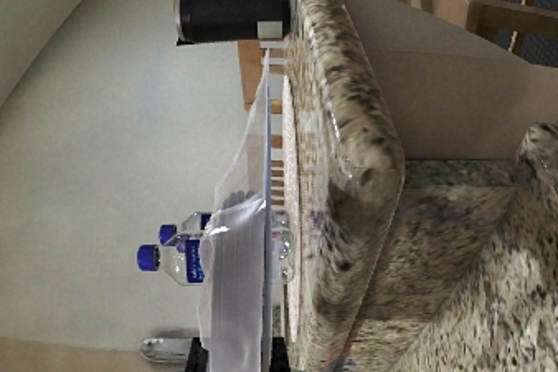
The forward offset of the black can @ (218,14) from the gripper's fingertips along the approach axis is twenty-six centimetres.
The arm's lateral step to align the jaws with the black can @ (218,14) is two centimetres to the left.
